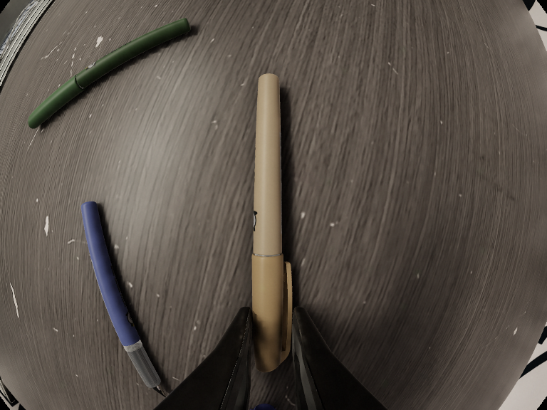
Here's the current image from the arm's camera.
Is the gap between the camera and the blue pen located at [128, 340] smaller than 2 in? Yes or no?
No.
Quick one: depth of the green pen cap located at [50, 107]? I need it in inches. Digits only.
3.6
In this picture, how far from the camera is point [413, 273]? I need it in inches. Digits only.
4.0
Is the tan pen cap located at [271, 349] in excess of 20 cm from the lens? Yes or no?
No.
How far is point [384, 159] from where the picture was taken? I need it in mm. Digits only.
103
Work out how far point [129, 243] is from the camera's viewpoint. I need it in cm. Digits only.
10.1
